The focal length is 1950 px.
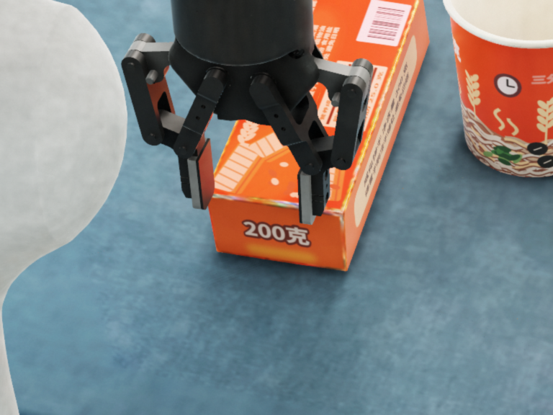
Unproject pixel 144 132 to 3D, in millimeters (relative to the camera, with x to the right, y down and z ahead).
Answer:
(-74, -42, 1091)

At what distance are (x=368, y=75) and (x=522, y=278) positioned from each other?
7.50 inches

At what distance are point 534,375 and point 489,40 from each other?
0.200 metres

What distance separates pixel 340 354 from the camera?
3.691ft

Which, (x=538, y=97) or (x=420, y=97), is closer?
(x=538, y=97)

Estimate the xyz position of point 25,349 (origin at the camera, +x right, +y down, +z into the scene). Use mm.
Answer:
(-148, 84, 1145)

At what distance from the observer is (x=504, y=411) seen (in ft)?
3.556

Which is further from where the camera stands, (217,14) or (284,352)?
(284,352)

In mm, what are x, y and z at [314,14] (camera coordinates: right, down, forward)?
(25, -127, 1279)

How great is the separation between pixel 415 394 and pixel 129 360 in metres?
0.168

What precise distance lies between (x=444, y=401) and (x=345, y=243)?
0.397 feet

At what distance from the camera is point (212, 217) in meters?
1.172

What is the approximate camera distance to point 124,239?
1.210 m

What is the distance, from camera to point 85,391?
3.666ft

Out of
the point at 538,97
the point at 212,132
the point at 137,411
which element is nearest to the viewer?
the point at 137,411

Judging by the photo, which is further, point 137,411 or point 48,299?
point 48,299

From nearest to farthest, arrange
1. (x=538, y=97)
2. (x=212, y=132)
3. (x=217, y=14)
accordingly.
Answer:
1. (x=217, y=14)
2. (x=538, y=97)
3. (x=212, y=132)

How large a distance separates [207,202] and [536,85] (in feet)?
0.700

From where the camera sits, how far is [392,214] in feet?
3.968

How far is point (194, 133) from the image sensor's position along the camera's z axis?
1.081 meters

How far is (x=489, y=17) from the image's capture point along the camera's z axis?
1247 mm

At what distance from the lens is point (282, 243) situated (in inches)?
46.12

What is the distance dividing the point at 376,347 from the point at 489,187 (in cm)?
15.3
